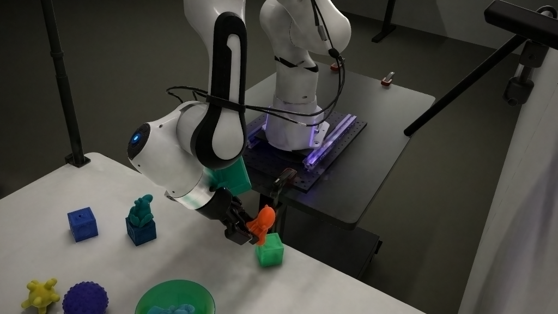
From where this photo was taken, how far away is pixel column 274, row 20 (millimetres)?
1107
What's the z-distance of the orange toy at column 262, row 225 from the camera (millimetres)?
956
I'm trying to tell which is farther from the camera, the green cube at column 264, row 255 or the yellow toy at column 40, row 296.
green cube
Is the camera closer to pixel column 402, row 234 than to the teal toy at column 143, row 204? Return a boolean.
False
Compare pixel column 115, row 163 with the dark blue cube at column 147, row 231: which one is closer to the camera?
dark blue cube at column 147, row 231
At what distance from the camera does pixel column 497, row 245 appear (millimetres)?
1517
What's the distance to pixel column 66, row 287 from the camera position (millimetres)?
980
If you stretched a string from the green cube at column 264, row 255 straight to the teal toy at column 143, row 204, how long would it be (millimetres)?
313
